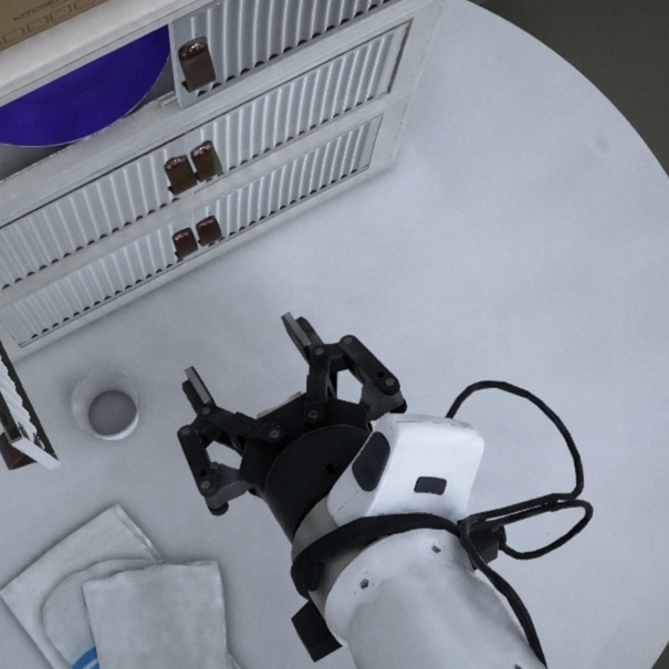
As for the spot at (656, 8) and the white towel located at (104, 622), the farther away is the spot at (656, 8).
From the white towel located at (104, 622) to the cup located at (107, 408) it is 0.2 metres.
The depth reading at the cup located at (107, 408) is 1.8 metres.
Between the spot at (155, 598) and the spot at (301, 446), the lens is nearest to the spot at (301, 446).
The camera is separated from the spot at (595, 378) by 1.8 metres.
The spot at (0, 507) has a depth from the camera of 1.8 metres.
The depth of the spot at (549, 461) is 1.8 metres.
